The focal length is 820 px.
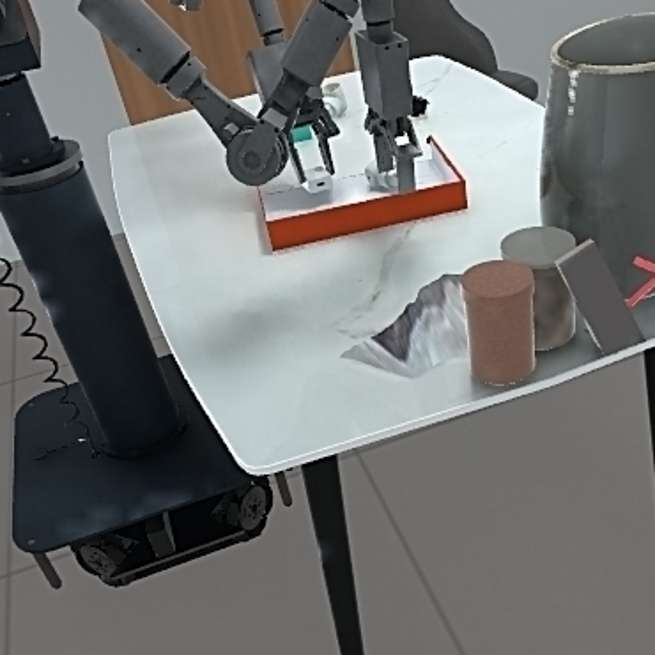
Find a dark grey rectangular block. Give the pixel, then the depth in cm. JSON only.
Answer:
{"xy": [583, 259], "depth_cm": 85.2}

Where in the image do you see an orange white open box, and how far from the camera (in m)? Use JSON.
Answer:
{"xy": [438, 174], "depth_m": 1.406}

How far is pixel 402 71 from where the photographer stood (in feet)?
3.48

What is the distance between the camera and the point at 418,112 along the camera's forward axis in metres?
1.13

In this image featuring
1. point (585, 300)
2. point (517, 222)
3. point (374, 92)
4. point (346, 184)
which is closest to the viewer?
point (585, 300)

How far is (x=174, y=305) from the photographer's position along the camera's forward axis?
1.18m

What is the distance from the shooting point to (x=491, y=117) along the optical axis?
1.60 meters

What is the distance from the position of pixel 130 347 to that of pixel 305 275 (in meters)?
0.53

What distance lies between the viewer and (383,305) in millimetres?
1082

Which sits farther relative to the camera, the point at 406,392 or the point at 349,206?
the point at 349,206

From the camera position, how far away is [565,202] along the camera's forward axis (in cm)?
92.4

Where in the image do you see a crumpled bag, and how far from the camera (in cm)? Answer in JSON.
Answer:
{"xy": [420, 326], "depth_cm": 96.9}

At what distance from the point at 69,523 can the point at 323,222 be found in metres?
0.76

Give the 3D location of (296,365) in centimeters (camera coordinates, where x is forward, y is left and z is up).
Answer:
(100.0, 3.7, -4.6)

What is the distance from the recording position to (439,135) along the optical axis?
1.56 metres

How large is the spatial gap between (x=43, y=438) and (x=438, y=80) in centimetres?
115.3

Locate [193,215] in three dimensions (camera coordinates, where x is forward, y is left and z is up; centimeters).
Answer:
(143.5, 22.3, 18.8)

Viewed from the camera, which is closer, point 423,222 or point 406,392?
point 406,392

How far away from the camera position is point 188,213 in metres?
1.45

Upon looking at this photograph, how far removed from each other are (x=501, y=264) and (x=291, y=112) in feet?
1.16
